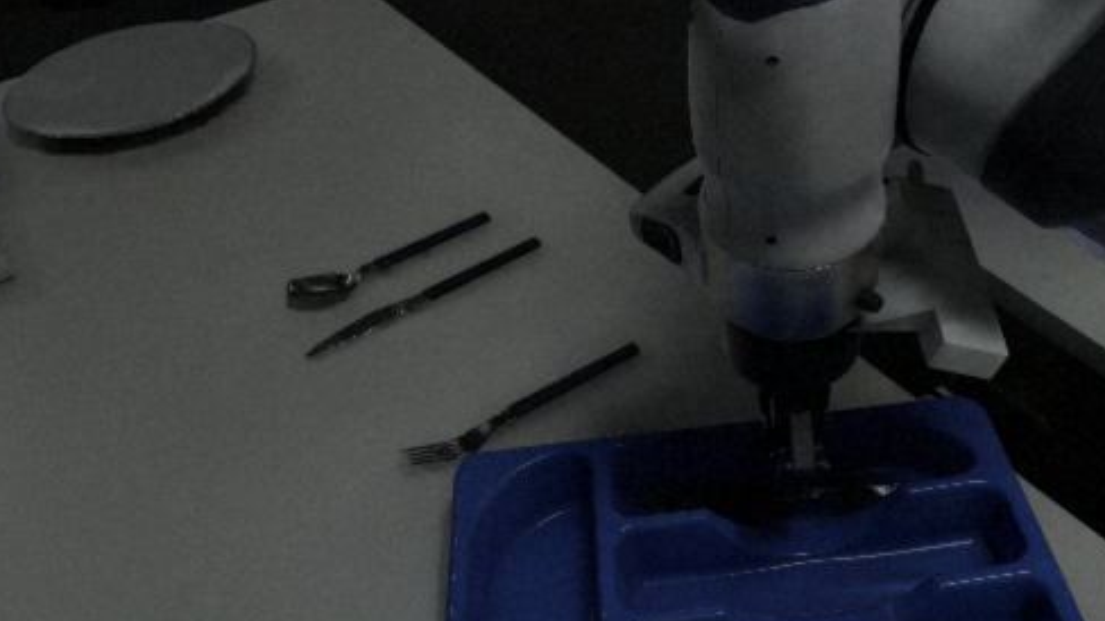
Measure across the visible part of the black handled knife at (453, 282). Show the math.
Physical size ~ 21.3 cm
Opposite edges: (310, 349), (541, 241)
Size in pixels = sqrt((541 - 310)**2 + (349 - 241)**2) = 255 px
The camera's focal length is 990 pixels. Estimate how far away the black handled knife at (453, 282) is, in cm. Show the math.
Depth = focal length * physical size / size in pixels = 990 * 21.3 / 255 = 82.7 cm
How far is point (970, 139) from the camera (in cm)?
41.2
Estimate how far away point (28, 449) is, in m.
0.729
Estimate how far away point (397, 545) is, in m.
0.649
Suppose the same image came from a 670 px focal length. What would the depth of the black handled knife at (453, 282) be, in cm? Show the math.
Depth = focal length * physical size / size in pixels = 670 * 21.3 / 255 = 56.0 cm
